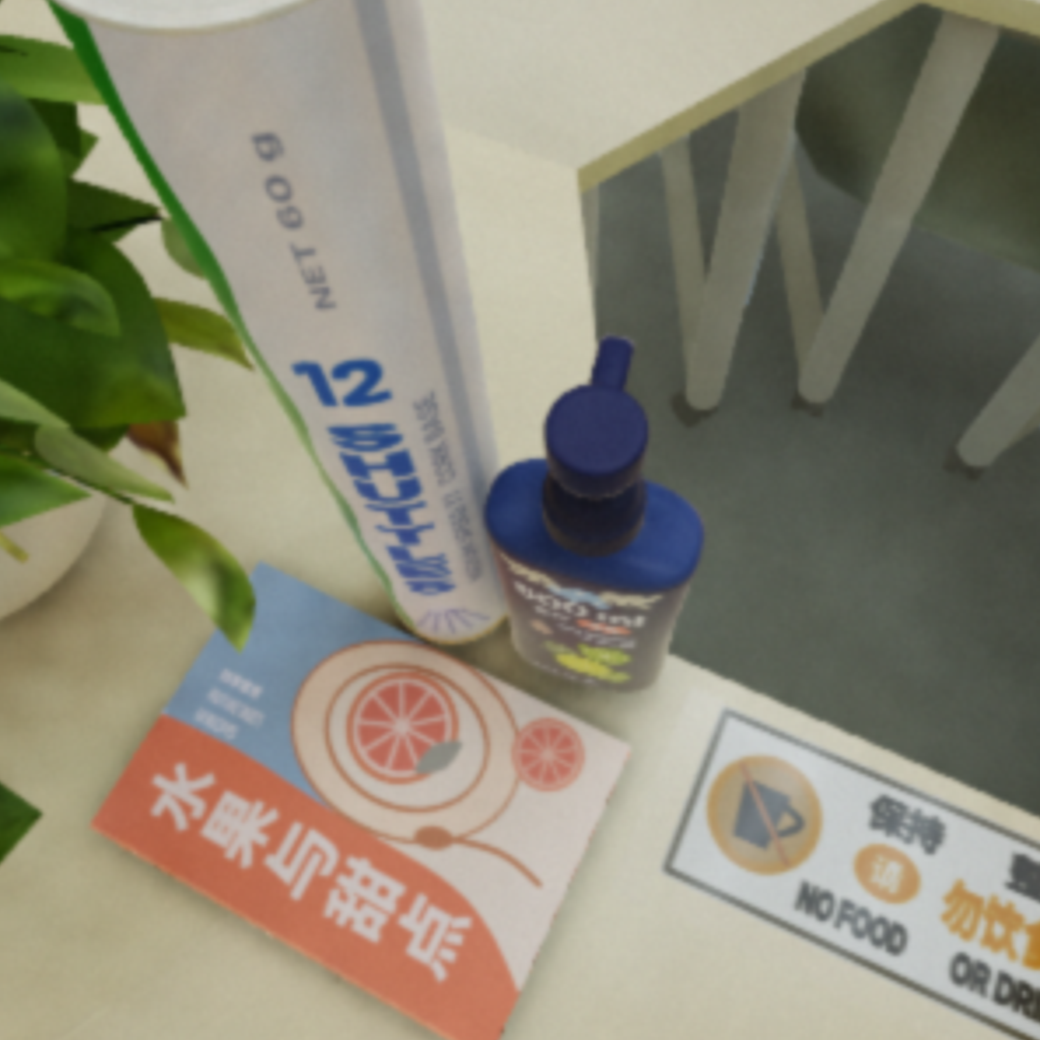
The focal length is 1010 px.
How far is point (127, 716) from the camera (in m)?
0.504
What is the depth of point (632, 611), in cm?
37.4
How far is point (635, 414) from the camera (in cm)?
29.7
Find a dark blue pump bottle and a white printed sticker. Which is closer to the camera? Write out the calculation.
Dark blue pump bottle: at (614, 597), depth: about 36.2 cm
White printed sticker: at (985, 884), depth: about 46.0 cm
Compare the depths: 36.2 < 46.0
Closer: dark blue pump bottle
